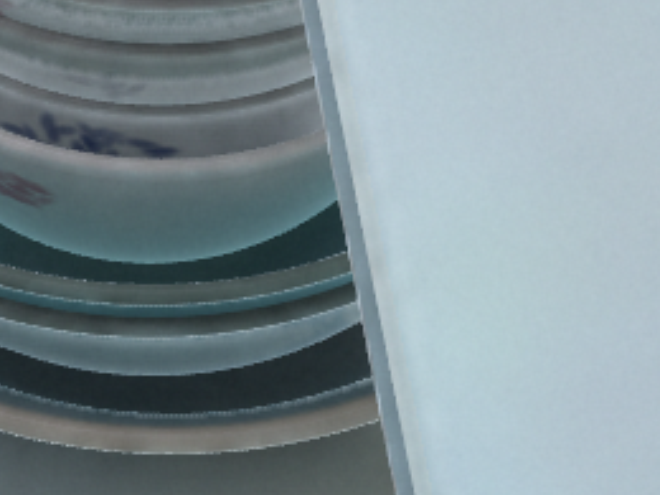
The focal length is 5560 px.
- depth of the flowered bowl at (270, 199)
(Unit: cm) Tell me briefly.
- Roughly 89.6 centimetres from the viewpoint.
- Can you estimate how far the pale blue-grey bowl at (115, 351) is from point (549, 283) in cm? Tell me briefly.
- Close to 27.0 centimetres.
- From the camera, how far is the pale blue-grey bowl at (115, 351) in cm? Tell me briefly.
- Depth: 90.4 centimetres.
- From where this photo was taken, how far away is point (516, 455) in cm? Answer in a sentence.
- It's roughly 62.6 centimetres from the lens.
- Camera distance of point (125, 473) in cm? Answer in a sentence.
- I'd say 95.2 centimetres.
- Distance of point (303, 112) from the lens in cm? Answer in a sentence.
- Point (303, 112) sits about 89.0 centimetres away.
